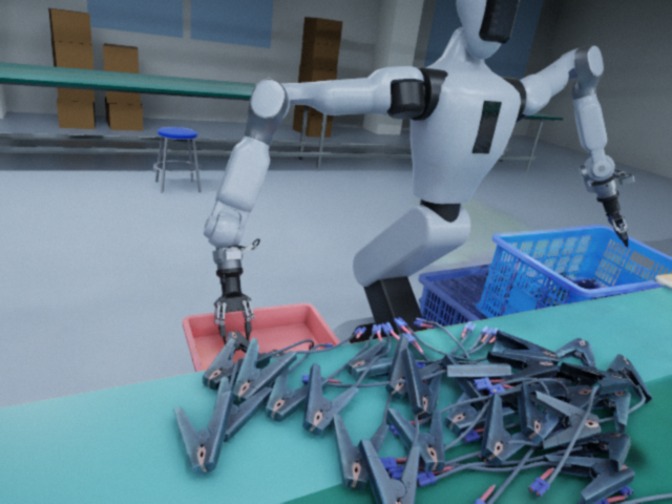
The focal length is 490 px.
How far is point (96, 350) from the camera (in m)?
2.03
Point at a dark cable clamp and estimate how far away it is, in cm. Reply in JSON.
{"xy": [491, 434], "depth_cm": 73.5}
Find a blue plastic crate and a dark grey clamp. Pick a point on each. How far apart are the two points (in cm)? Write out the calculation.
Blue plastic crate: pixel (601, 235), depth ≈ 205.4 cm
Dark grey clamp: pixel (519, 349), depth ≈ 98.6 cm
Gap in the image plane ≈ 79.2 cm
Depth gap = 205.4 - 98.6 = 106.8 cm
Distance = √(gap in the image plane² + depth gap²) = √(79.2² + 106.8²) = 133.0 cm
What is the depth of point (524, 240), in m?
1.88
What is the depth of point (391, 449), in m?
0.73
